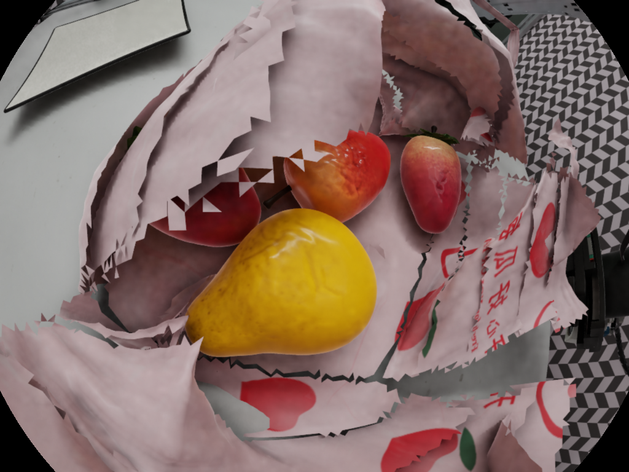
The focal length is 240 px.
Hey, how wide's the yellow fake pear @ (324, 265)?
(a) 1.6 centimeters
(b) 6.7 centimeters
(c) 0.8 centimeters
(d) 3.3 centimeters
(b) 6.7 centimeters
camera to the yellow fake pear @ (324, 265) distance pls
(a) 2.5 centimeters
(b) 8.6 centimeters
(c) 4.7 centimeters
(b) 8.6 centimeters
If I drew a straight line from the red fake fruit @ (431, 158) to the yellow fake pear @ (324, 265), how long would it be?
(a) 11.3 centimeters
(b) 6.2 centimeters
(a) 11.3 centimeters
